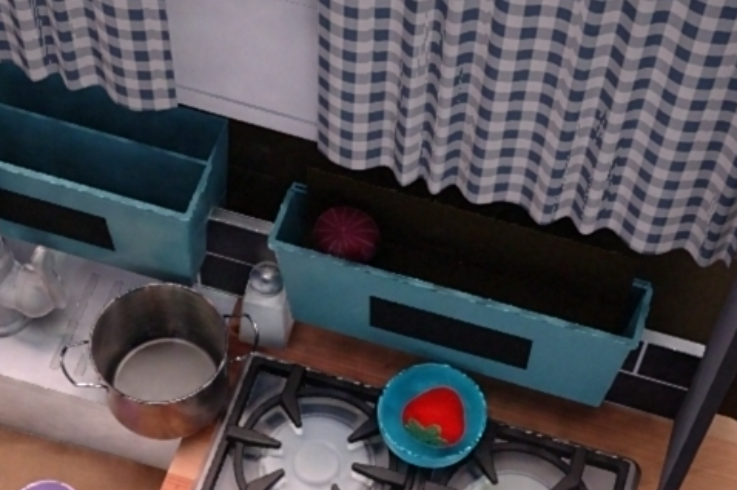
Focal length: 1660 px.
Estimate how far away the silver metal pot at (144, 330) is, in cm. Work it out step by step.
True size ≈ 10.5 cm
Edges: (106, 305), (224, 402)
Apparent size = √((224 − 106)² + (402 − 305)²) = 153 px
Distance from the camera = focal length × true size / apparent size = 1660 × 10.5 / 153 = 113.9 cm
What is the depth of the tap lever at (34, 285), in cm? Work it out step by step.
True size ≈ 3.7 cm
Edges: (24, 264), (47, 312)
Apparent size = √((47 − 24)² + (312 − 264)²) = 53 px
Distance from the camera = focal length × true size / apparent size = 1660 × 3.7 / 53 = 115.9 cm
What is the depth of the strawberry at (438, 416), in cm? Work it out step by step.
True size ≈ 4.2 cm
Edges: (402, 421), (464, 414)
Apparent size = √((464 − 402)² + (421 − 414)²) = 62 px
Distance from the camera = focal length × true size / apparent size = 1660 × 4.2 / 62 = 112.5 cm
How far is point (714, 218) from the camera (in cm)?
95.6
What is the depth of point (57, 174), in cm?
114.0
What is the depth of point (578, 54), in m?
0.87
